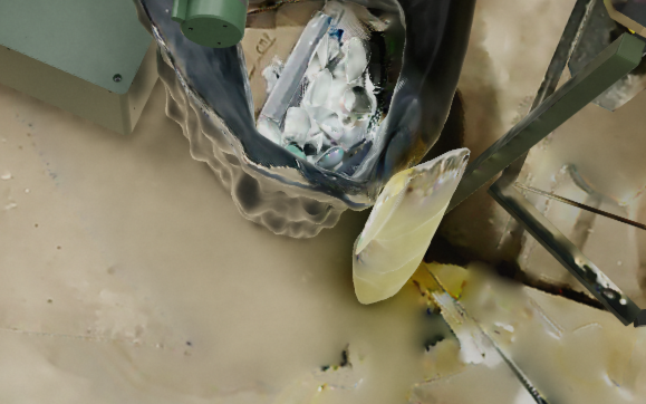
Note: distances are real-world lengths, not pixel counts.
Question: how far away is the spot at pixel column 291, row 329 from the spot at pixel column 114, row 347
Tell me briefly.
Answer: It's about 27cm.

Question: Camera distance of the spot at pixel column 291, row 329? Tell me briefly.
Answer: The spot at pixel column 291, row 329 sits about 228cm away.

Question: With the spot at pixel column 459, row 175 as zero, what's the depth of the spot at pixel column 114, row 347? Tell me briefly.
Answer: The spot at pixel column 114, row 347 sits 40cm further back.

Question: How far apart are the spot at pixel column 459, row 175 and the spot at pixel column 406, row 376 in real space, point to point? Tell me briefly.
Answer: Looks like 52cm.

